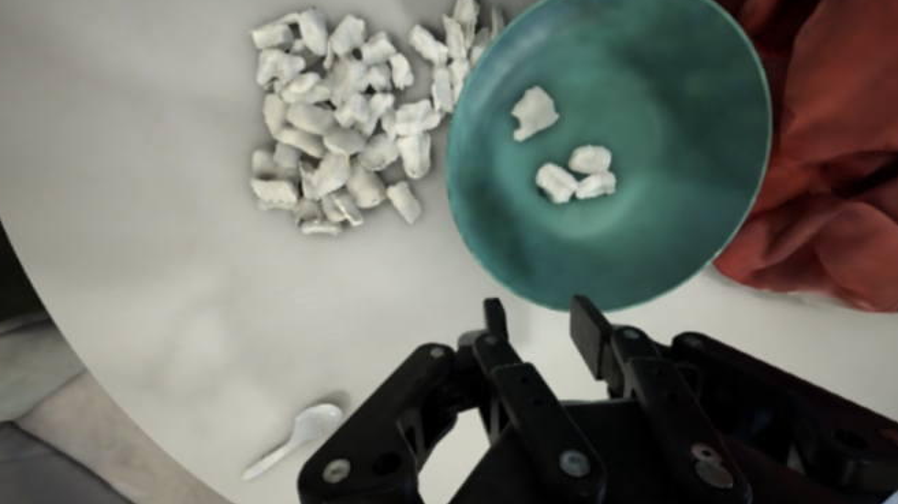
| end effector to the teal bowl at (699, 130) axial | 2.8 in |
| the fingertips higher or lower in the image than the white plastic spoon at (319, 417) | higher |
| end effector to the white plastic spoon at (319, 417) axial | 5.0 in |
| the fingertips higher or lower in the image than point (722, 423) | higher |
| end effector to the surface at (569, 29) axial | 2.7 in |
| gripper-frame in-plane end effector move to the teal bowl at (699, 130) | 4.5 in right, then 3.4 in up |
